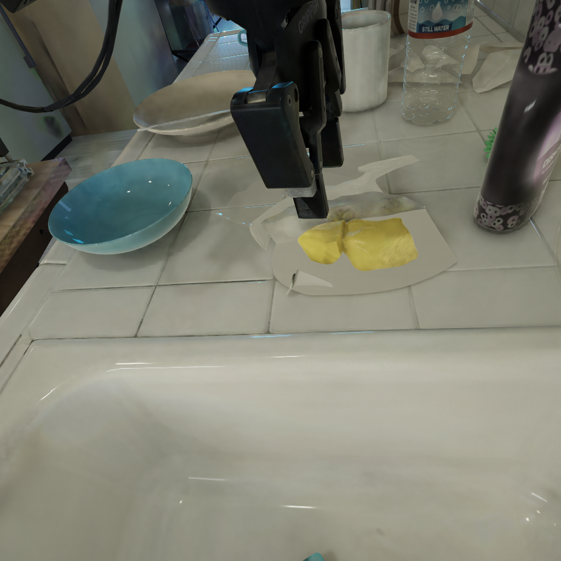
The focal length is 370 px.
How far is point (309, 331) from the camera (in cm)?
27.7
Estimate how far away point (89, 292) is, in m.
0.35
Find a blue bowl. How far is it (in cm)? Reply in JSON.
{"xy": [104, 224], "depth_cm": 40.1}
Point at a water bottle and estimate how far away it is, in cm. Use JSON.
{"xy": [436, 40], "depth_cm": 38.7}
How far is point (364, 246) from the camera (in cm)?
28.8
